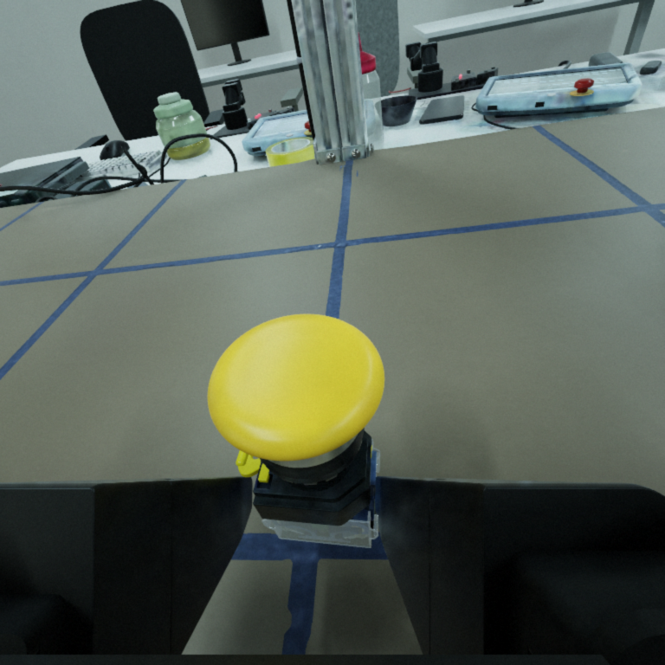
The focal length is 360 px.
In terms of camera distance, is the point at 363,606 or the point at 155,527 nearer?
the point at 155,527

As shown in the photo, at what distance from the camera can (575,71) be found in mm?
780

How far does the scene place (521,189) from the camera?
0.340 metres

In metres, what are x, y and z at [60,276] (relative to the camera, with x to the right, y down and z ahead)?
(-0.274, -0.056, 0.363)

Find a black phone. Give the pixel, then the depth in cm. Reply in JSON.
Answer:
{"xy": [435, 112], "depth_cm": 83.9}

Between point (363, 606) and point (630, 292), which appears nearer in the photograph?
point (363, 606)

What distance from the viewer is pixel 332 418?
6.7 centimetres

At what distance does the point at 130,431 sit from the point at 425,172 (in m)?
0.379

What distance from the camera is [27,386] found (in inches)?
9.73

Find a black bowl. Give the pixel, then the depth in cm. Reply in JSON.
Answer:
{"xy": [403, 112], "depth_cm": 81.7}

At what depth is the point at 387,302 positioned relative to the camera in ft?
0.820

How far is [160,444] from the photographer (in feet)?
0.636

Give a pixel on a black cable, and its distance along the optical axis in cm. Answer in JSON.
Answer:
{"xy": [101, 190], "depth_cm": 53.5}

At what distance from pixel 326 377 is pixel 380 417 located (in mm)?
119

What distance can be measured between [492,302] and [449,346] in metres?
0.049

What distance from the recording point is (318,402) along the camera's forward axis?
2.73 inches

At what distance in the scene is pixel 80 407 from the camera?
224 mm

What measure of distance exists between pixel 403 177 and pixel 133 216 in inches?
13.18

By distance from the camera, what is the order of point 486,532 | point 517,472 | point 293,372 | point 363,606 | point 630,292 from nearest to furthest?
1. point 486,532
2. point 293,372
3. point 363,606
4. point 517,472
5. point 630,292

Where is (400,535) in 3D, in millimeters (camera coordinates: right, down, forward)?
(17, 49, 88)
